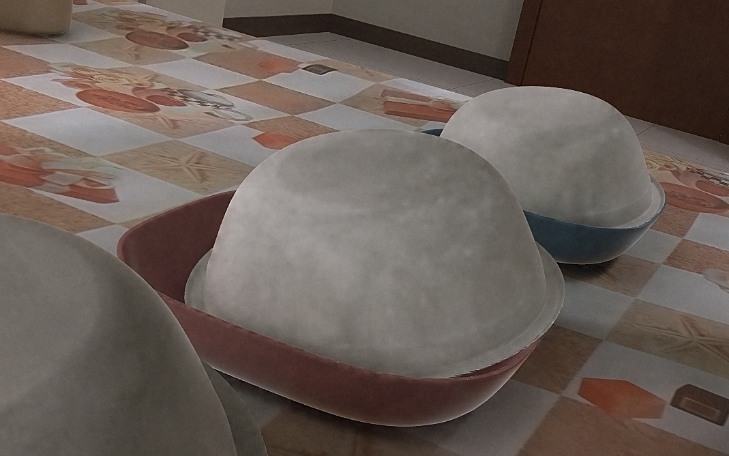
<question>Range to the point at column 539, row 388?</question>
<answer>350 millimeters.</answer>
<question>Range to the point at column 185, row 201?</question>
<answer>466 millimeters.</answer>
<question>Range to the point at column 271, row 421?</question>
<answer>295 millimeters.</answer>
